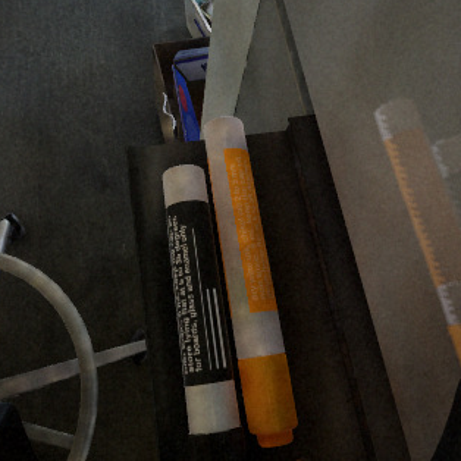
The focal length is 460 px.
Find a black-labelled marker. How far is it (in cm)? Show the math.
Location: (203, 322)
Opposite edges: (178, 166), (215, 432)
Size in pixels = sqrt((215 - 178)**2 + (432 - 166)**2) = 269 px
Real size ~ 9.1 cm
Distance from the camera = focal length * real size / size in pixels = 460 * 9.1 / 269 = 15.6 cm
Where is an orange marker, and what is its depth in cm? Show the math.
Location: (250, 303)
Opposite edges: (224, 116), (261, 356)
Size in pixels = sqrt((261 - 224)**2 + (356 - 116)**2) = 243 px
Real size ~ 9.1 cm
Distance from the camera = focal length * real size / size in pixels = 460 * 9.1 / 243 = 17.2 cm
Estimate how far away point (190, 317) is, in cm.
15.7
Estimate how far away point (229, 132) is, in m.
0.18
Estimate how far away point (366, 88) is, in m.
0.15
